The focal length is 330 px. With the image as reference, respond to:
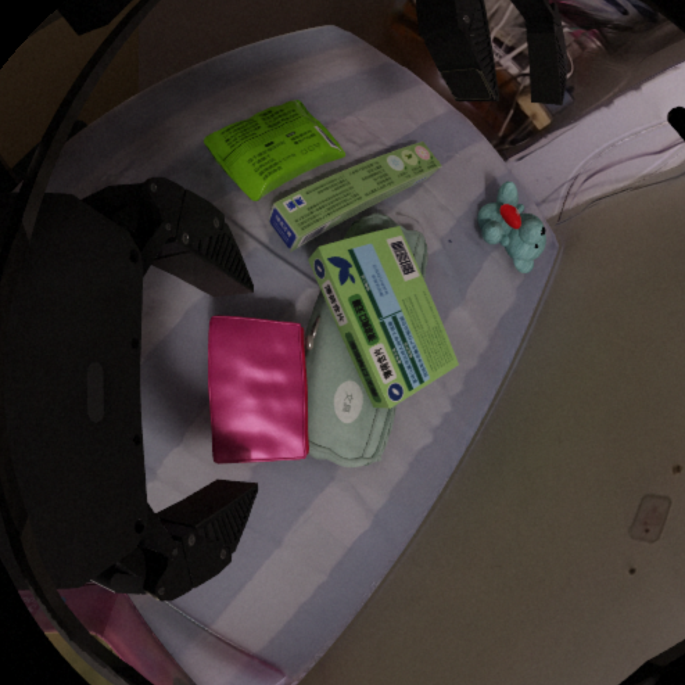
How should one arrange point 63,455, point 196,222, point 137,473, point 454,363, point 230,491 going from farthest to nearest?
point 454,363 → point 230,491 → point 196,222 → point 137,473 → point 63,455

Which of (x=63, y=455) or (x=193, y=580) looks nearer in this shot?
(x=63, y=455)

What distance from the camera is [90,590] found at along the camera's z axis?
0.526 ft

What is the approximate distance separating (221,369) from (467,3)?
0.253 metres

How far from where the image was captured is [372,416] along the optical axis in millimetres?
244

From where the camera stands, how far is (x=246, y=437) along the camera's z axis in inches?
7.98

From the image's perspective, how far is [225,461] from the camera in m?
0.196

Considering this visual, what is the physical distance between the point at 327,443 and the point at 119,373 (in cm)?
18.0

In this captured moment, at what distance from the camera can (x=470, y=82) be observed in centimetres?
12.8

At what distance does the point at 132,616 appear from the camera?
0.167m

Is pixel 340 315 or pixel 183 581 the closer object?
pixel 183 581

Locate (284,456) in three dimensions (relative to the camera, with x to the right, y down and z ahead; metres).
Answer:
(-0.040, 0.076, 0.209)

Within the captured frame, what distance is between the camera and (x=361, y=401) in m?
0.244

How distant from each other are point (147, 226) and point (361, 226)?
19.7 centimetres

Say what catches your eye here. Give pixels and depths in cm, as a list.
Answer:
- teal plush bear (510, 221): 31.2 cm
- pink zip pouch (250, 429): 20.4 cm
- green flat medicine box (390, 359): 22.9 cm
- green plastic packet (253, 147): 24.5 cm
- long green carton (294, 226): 24.7 cm

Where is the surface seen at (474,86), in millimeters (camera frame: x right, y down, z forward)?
(65, -139, 129)

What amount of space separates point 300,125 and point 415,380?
253mm

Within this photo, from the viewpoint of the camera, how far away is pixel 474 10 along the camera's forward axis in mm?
95
